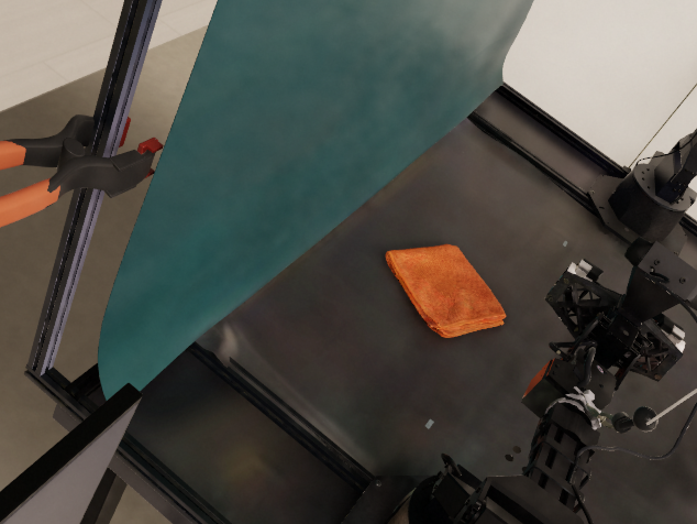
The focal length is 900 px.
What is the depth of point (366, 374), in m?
1.183
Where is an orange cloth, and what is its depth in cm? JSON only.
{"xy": [451, 297], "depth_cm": 133.7}
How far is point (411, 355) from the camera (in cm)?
124.2
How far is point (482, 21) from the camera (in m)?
1.493
